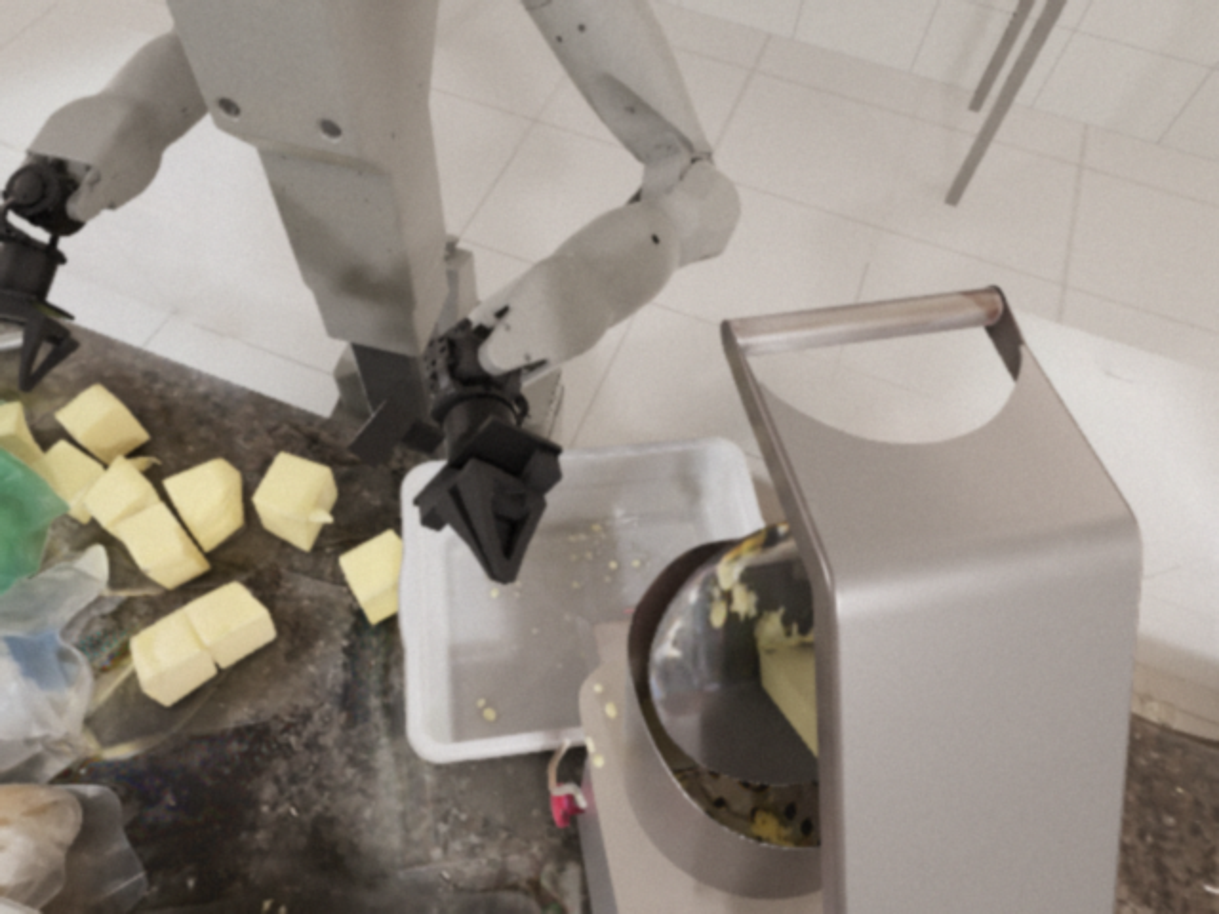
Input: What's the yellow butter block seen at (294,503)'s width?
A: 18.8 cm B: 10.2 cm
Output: B
